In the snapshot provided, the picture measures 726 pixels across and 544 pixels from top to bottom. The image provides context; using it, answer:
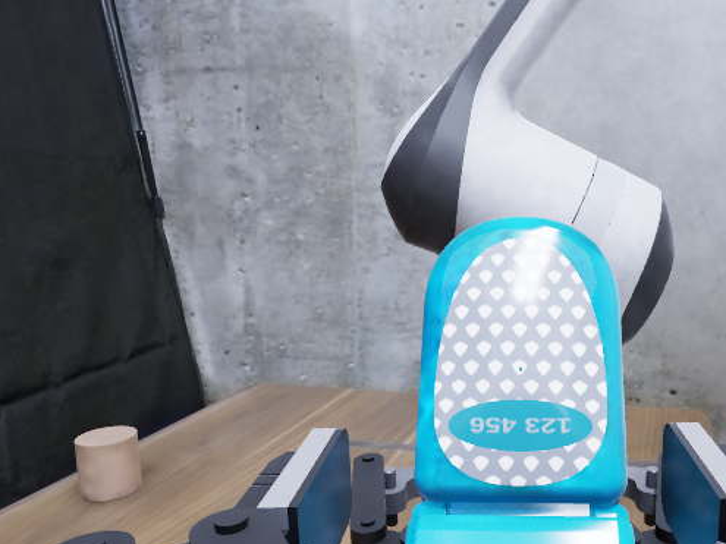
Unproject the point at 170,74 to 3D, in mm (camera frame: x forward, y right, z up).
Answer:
(1214, -286, 322)

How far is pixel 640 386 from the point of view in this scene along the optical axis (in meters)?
0.935

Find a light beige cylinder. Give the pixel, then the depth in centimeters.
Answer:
[110, 468], 77.3 centimeters

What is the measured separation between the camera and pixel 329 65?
3.584ft

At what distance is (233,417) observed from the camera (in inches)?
40.31

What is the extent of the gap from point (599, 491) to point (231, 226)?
1096 millimetres

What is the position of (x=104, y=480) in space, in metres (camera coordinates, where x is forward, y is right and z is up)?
(0.773, -0.250, -0.220)

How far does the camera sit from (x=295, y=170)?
1138mm

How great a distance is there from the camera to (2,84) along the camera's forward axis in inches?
39.34

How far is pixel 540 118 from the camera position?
95.8 centimetres

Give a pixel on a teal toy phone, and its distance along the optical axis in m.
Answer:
(517, 519), 0.144 m

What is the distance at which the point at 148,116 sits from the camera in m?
1.242

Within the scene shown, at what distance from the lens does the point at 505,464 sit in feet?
0.482
